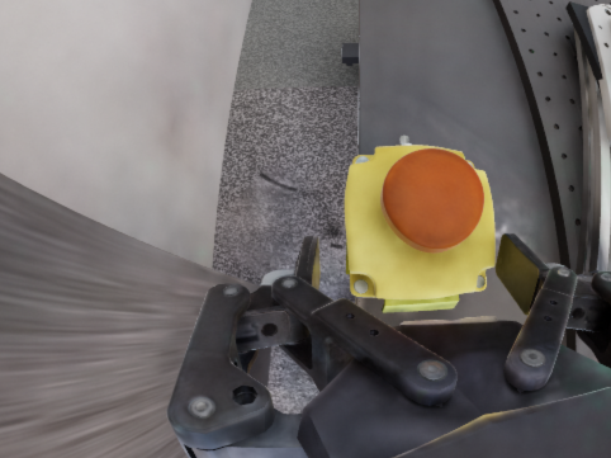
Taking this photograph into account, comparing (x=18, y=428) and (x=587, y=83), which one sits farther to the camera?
(x=587, y=83)

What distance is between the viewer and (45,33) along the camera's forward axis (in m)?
0.323

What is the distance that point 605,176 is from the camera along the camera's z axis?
0.589 ft

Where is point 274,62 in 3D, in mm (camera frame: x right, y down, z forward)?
(-116, -569, 1148)

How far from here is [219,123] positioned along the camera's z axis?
3.383 feet

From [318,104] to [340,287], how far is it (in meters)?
0.567

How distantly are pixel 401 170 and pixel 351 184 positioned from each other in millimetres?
32

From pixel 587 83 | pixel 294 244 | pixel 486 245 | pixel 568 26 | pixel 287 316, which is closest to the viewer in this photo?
pixel 287 316

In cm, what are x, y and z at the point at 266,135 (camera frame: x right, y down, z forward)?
(-12.2, -28.7, 108.1)

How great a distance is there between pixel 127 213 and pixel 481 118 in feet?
1.835

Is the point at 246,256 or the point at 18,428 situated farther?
the point at 246,256

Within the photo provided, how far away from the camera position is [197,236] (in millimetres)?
893

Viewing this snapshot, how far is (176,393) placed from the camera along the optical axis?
73mm

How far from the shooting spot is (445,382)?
0.224 ft

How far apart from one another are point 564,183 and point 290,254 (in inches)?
32.21

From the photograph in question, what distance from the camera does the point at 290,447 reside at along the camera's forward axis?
0.069 m

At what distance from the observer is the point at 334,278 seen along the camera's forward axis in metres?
0.960

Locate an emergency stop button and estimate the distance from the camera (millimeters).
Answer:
[445, 246], 122 millimeters
